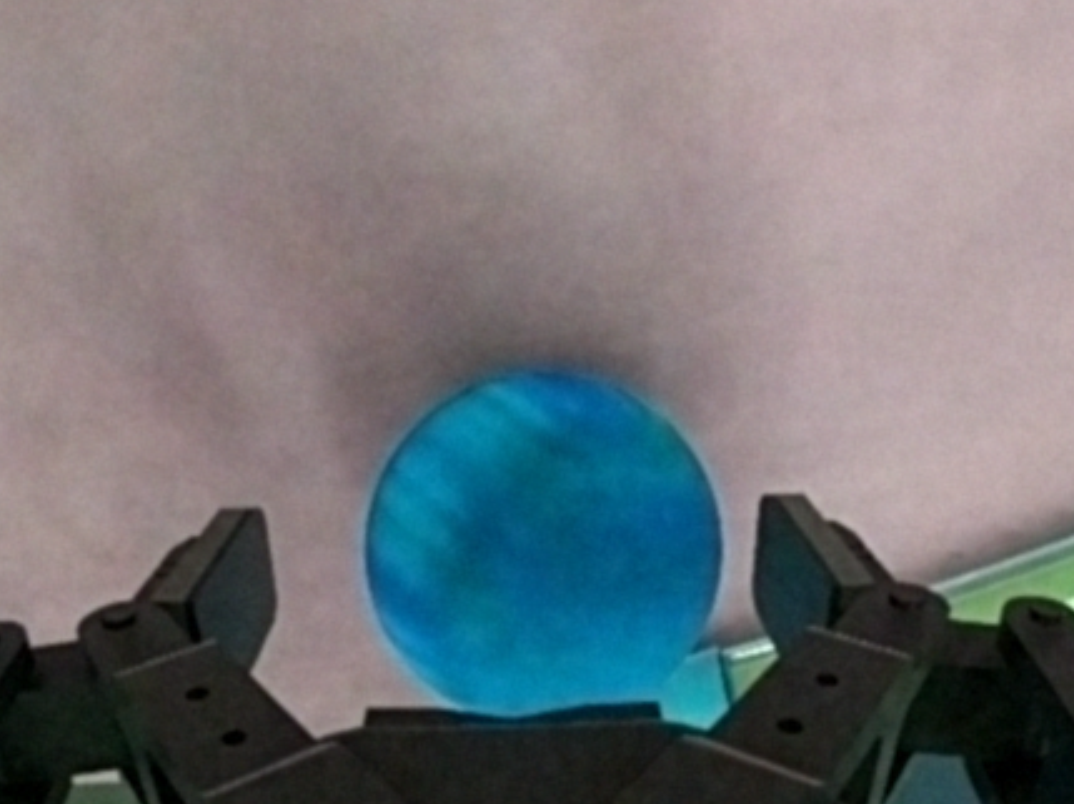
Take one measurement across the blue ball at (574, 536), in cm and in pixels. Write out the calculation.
Actual span ~ 5.8 cm
Edge pixels: (365, 565), (720, 517)
Span in the image = sqrt((720 - 365)**2 + (565 - 517)**2) = 358 px
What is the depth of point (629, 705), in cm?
9.0
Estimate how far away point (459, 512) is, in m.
0.13
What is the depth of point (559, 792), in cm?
7.6
